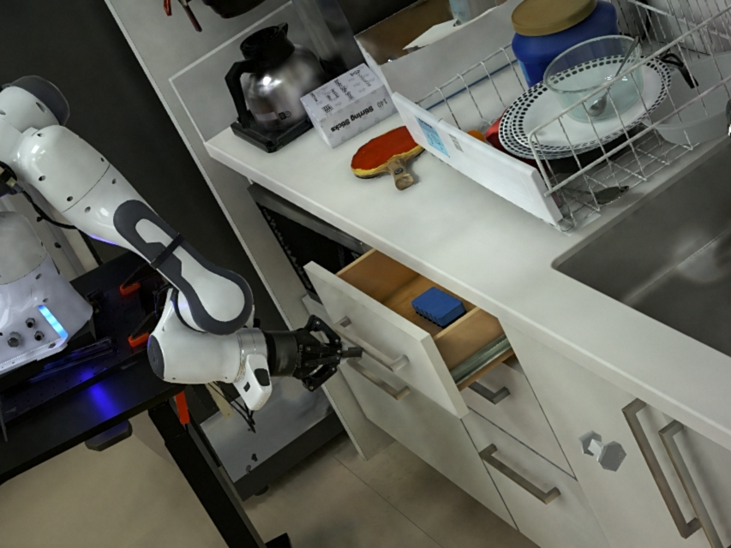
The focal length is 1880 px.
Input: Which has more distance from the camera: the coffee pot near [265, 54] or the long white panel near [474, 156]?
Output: The coffee pot.
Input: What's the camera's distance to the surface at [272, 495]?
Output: 4.31 meters.
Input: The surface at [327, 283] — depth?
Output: 3.19 meters.
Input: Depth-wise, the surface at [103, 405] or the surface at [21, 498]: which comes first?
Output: The surface at [103, 405].
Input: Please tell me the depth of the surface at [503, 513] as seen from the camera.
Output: 3.65 meters.
